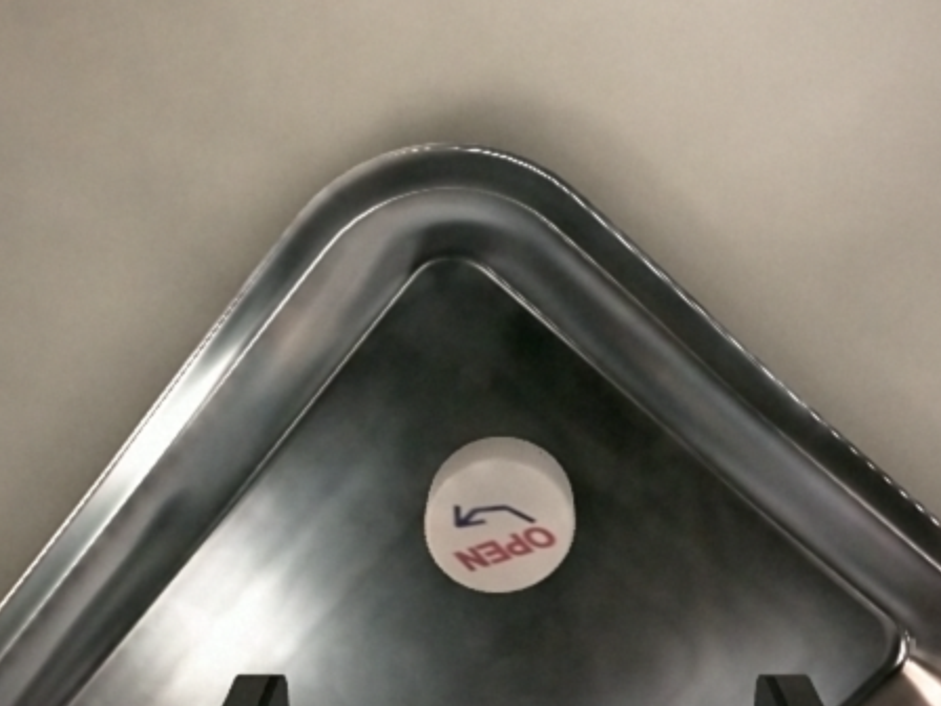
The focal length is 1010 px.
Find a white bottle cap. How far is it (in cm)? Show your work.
Pixel: (498, 488)
Opposite edges: (499, 437), (499, 592)
Apparent span = 592 - 437 = 155 px
Physical span ≈ 3.3 cm
Depth = focal length × physical span / apparent span = 1010 × 3.3 / 155 = 21.5 cm
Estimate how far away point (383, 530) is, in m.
0.225
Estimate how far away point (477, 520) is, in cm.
21.0
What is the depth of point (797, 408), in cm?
19.5
